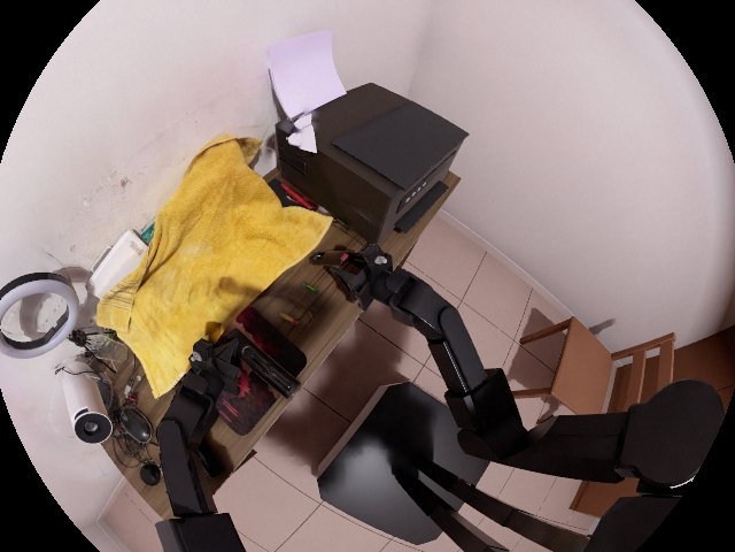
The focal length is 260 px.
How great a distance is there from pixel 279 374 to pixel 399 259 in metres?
0.385

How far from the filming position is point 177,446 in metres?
0.256

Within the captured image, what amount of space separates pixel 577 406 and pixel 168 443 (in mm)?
1386

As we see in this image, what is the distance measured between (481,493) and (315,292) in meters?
0.626

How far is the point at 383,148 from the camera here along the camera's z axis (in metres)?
0.519

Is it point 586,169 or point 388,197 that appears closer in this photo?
point 388,197

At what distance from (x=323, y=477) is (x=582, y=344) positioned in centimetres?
128.4

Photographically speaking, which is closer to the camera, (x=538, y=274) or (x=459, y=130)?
(x=459, y=130)

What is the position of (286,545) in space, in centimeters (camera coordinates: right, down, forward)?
(-40.1, 133.3, 77.6)

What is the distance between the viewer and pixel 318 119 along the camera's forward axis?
55.4 centimetres

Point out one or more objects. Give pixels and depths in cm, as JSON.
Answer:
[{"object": "black printer", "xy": [389, 137], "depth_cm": 54.1}, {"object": "ring light", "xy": [72, 313], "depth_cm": 26.6}, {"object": "white paper", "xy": [302, 81], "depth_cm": 52.5}, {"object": "white projector", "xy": [95, 395], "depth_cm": 30.5}, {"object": "yellow towel", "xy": [195, 274], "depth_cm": 52.0}, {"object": "clear container", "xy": [115, 349], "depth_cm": 39.5}]

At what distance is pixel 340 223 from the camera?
669mm

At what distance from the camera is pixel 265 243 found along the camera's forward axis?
22.56 inches

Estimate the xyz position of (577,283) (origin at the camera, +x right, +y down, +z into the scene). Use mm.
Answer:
(1311, 47, 1294)

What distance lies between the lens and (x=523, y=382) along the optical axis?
1.299 m

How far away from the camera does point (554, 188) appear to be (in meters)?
1.025

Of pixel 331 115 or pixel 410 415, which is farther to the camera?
pixel 410 415

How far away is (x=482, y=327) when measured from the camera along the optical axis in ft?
4.628
